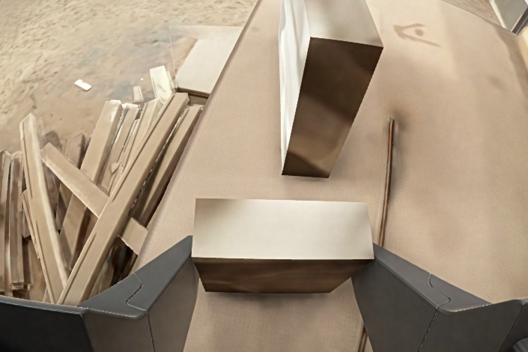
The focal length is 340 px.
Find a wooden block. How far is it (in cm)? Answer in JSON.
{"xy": [284, 233], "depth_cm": 9.6}
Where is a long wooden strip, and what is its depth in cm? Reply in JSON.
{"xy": [105, 127], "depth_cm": 112.7}
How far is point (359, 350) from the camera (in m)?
0.132
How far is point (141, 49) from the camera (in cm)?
144.7
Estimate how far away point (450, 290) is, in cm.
6.9
